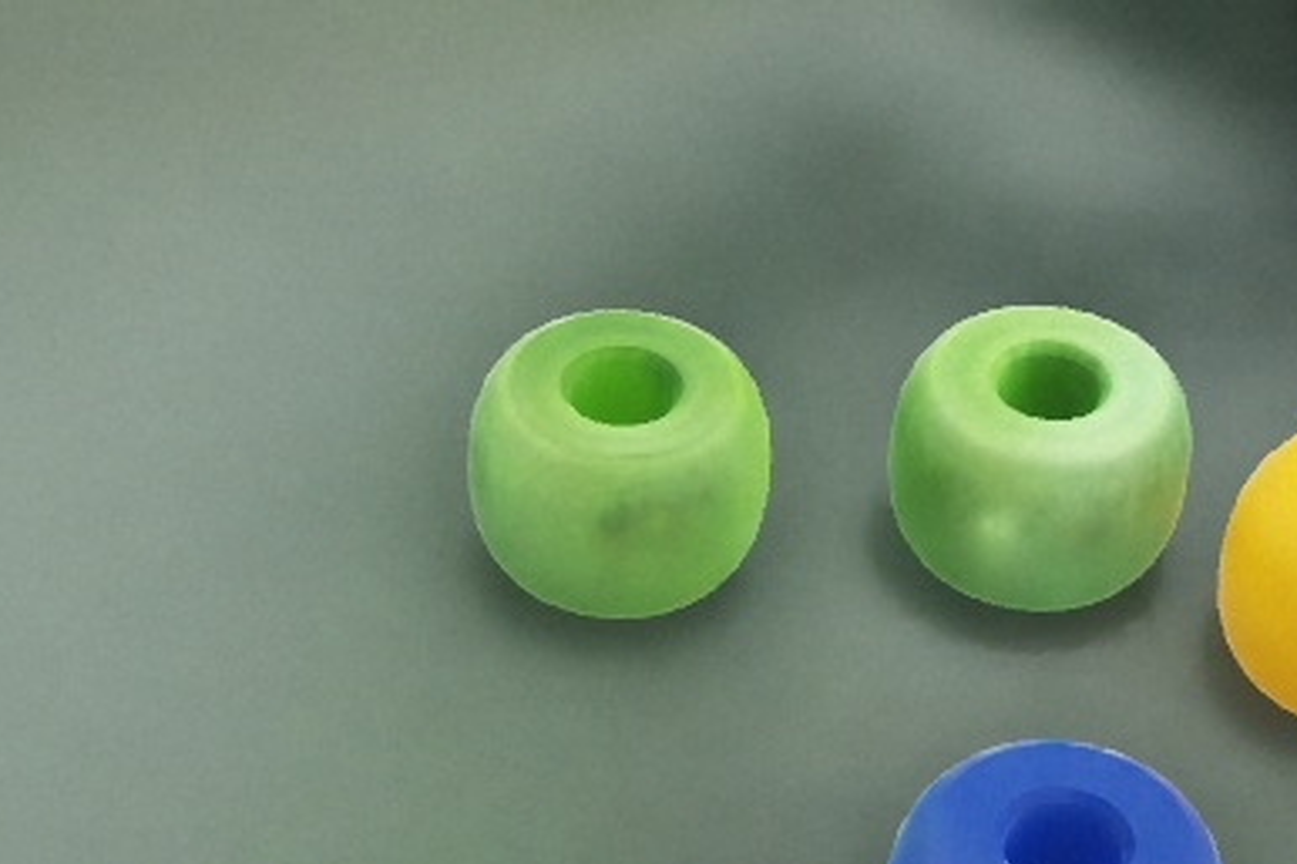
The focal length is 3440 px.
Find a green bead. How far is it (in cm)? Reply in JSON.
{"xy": [1023, 398], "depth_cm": 33.0}
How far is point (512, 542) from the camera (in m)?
0.319
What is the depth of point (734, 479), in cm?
31.6
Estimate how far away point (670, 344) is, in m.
0.323
